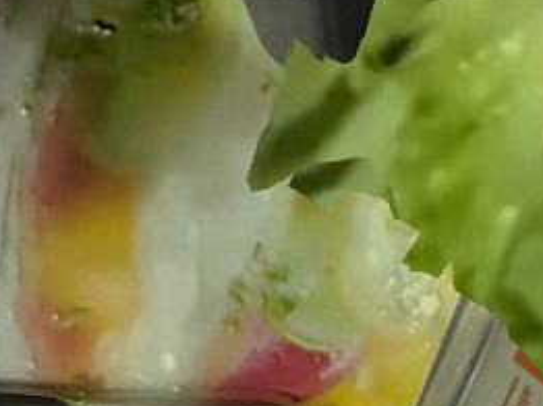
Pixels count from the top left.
How much distance separates the camera from the point at (164, 222)? Use mm.
around 270 millimeters
Please report the distance between the lens and the point at (144, 156). Use mm.
around 267 millimeters
The point at (336, 21) — depth? Use mm.
around 86 millimeters
What distance separates the point at (40, 5) from the camera? Use mm.
around 258 millimeters
What's the length of the vector from the point at (421, 359) to the point at (94, 380)? Use mm.
around 151 millimeters
the camera and the point at (421, 359) more than 100 millimeters apart?
yes
how far is the point at (40, 5) from the point at (336, 21) in real life
Use mm.
around 212 millimeters
